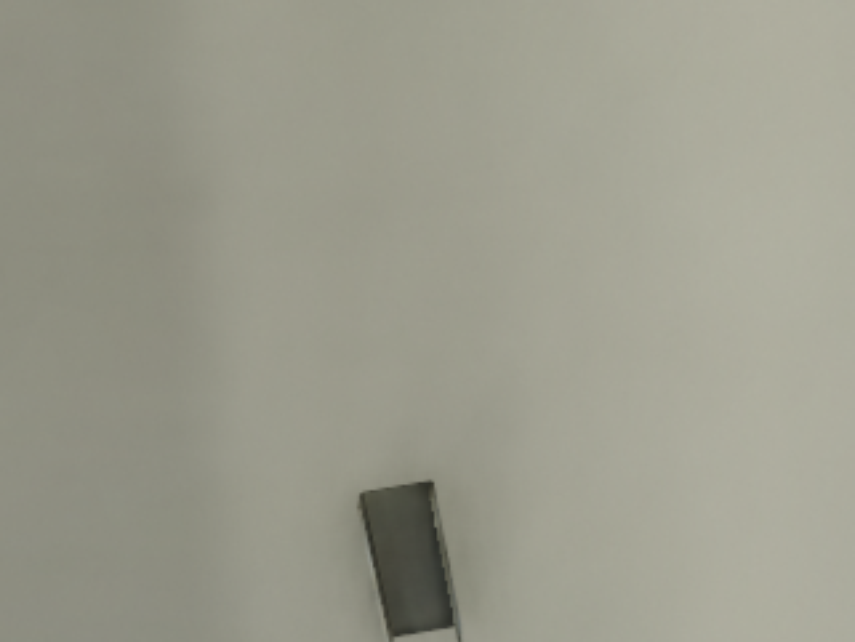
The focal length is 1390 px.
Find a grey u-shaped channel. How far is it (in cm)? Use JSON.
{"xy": [387, 518], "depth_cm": 17.5}
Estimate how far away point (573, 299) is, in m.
0.17
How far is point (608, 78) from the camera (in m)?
0.16
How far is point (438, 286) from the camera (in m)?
0.17
